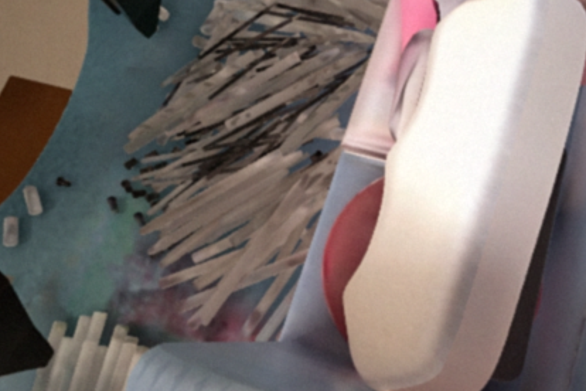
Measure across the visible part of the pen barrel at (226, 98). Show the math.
True size ≈ 12.6 cm
Edge pixels: (167, 134), (298, 56)
Apparent size = √((298 − 167)² + (134 − 56)²) = 152 px
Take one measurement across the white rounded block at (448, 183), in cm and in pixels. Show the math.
True size ≈ 6.1 cm
Edge pixels: (385, 170), (557, 206)
Apparent size = √((557 − 385)² + (206 − 170)²) = 176 px
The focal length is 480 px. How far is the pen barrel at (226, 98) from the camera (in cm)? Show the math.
Depth = focal length × true size / apparent size = 480 × 12.6 / 152 = 39.8 cm
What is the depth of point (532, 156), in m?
0.142
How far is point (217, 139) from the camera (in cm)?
38.5
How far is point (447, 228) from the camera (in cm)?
14.6
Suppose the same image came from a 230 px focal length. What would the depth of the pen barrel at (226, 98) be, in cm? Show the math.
Depth = focal length × true size / apparent size = 230 × 12.6 / 152 = 19.1 cm
